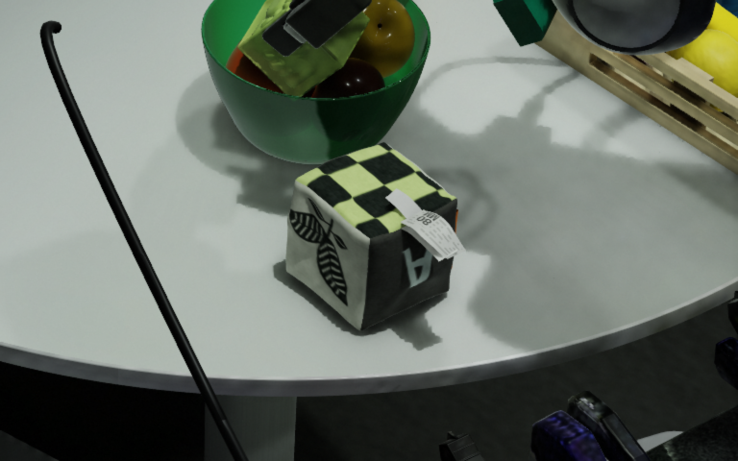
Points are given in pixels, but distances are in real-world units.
From the spot at (109, 26), how far is the spot at (730, 409)?
Answer:
1.9 feet
How far off is the spot at (104, 216) from whoever took this picture?
Answer:
6.3 feet
Find the depth of the spot at (730, 409).
Answer:
5.7 feet
